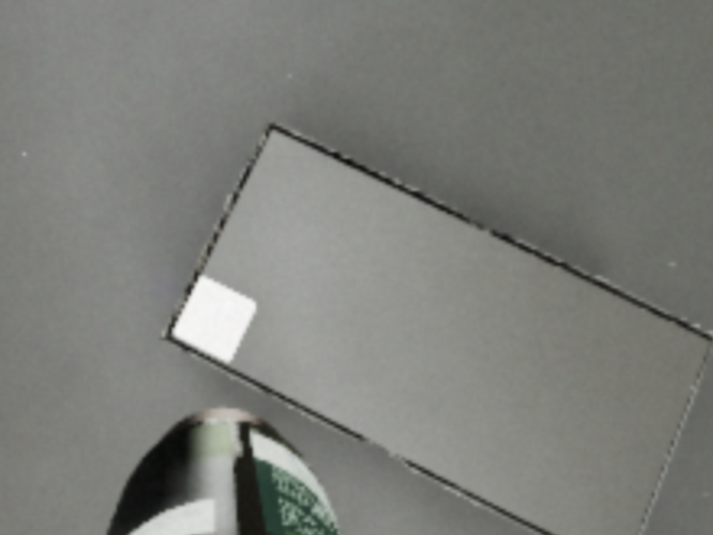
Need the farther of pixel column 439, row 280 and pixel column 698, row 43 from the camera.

Pixel column 698, row 43

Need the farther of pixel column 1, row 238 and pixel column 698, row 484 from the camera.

Pixel column 698, row 484

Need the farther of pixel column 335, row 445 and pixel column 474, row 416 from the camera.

Pixel column 335, row 445

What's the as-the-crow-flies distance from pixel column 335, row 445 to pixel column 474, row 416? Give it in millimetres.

96 mm

